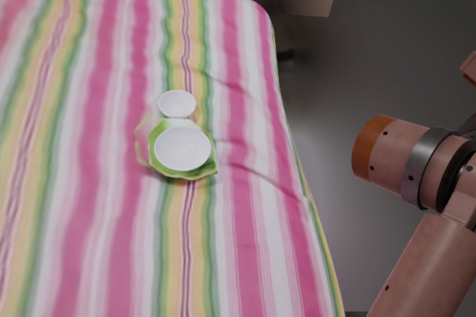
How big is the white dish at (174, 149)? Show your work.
Physical span ≈ 7.7 cm
Edge pixels: (154, 148), (210, 148)
Span in the image = 210 - 154 = 56 px
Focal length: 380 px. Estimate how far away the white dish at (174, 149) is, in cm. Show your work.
Distance from the camera = focal length * physical span / span in the image = 380 * 7.7 / 56 = 52.2 cm
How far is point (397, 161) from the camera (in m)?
0.262
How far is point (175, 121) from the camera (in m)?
0.563
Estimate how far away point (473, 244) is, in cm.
22.5
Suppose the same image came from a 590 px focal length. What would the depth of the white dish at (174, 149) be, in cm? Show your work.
Distance from the camera = focal length * physical span / span in the image = 590 * 7.7 / 56 = 81.1 cm
